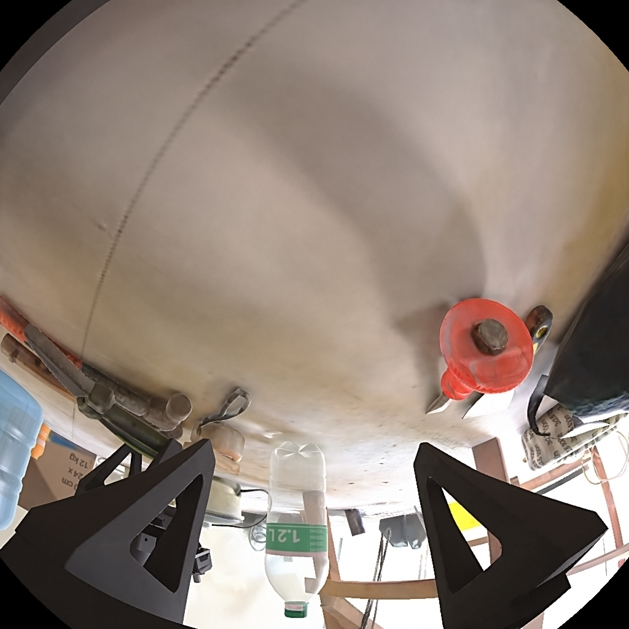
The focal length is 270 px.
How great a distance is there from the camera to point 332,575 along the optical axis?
1.614 ft

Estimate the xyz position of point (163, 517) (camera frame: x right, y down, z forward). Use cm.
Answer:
(-10.4, 14.0, 13.1)

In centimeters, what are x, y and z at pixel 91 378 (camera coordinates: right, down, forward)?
(-28.1, 8.0, 25.7)

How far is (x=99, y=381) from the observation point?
0.864 feet

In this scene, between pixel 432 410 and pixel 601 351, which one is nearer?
pixel 601 351

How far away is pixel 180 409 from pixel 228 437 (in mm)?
91

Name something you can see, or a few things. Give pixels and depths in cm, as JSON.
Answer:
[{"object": "black plastic bag", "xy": [574, 373], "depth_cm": 19.5}, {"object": "chisel", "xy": [486, 365], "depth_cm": 15.9}, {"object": "pliers", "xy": [148, 438], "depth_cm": 17.5}, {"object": "clear water bottle", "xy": [303, 474], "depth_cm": 32.2}]

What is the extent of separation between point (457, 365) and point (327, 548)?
0.995 feet

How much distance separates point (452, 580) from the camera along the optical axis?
0.05 metres

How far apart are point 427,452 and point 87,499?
109 millimetres

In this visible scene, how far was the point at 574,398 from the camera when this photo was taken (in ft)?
0.63

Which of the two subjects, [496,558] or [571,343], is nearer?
[571,343]

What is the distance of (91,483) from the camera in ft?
0.47

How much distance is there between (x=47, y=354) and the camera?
12.3 cm

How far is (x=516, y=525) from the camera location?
3.7cm

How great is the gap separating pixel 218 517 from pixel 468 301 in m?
0.70

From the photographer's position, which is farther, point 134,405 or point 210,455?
point 134,405

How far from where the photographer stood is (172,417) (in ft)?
0.92
